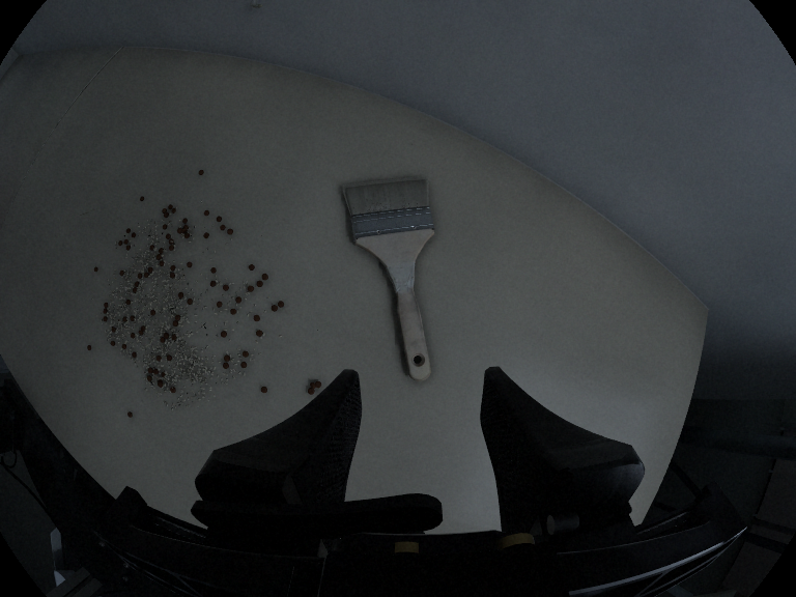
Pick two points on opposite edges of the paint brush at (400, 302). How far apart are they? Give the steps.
Actual span ≈ 22.7 cm
Endpoints: (385, 180), (411, 379)
Apparent span = √((411 − 385)² + (379 − 180)²) = 201 px
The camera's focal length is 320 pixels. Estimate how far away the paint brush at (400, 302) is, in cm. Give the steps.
Distance = focal length × actual span / apparent span = 320 × 22.7 / 201 = 36.1 cm
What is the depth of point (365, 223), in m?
0.347
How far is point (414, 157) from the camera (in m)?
0.381
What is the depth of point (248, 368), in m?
0.320
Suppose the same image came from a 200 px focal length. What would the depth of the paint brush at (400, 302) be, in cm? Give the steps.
Distance = focal length × actual span / apparent span = 200 × 22.7 / 201 = 22.6 cm
